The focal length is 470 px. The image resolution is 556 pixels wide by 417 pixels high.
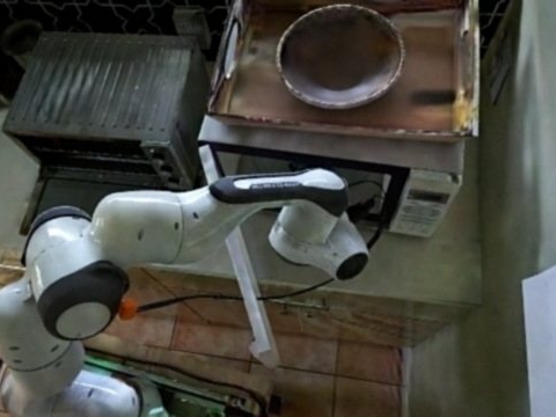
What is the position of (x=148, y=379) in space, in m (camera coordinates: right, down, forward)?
(-0.328, 0.433, 1.183)

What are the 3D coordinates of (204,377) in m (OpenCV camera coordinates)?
(-0.191, 0.437, 1.217)

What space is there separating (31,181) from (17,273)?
1.488 ft

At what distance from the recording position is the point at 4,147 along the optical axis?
136.4 cm

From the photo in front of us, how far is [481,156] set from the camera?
3.977ft

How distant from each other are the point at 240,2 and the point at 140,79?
0.950ft

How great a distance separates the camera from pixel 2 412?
77.00 inches

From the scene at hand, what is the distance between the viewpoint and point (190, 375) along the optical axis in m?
1.21

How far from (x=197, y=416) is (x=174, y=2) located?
106.4 centimetres

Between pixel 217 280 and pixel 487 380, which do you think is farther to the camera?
pixel 217 280

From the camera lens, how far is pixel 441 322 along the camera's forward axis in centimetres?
132.8

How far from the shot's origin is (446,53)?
3.240 feet

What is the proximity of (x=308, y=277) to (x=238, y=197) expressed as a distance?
0.49 metres

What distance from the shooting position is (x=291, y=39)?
3.201 feet

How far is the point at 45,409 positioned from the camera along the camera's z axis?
31.29 inches

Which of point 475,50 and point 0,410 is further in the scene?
point 0,410

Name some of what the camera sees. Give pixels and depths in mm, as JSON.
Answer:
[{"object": "basket", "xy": [324, 74], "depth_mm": 978}, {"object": "drawer", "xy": [306, 299], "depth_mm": 1300}]

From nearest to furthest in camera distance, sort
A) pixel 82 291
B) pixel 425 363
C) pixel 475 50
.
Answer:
pixel 82 291 < pixel 475 50 < pixel 425 363
